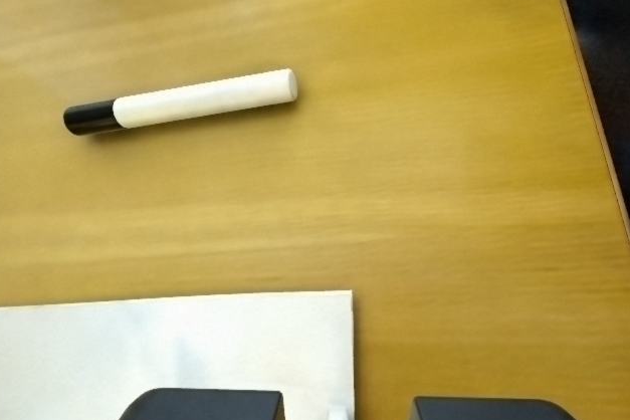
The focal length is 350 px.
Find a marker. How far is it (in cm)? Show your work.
Location: (126, 116)
Endpoints: (202, 83), (207, 115)
Span in the image = √((207 − 202)² + (115 − 83)²) = 32 px
True span ≈ 1.7 cm
Depth = focal length × true span ÷ span in the image = 350 × 1.7 ÷ 32 = 18.6 cm
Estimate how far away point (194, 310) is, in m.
0.17
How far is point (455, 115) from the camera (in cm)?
17.5
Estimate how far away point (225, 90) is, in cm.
19.0
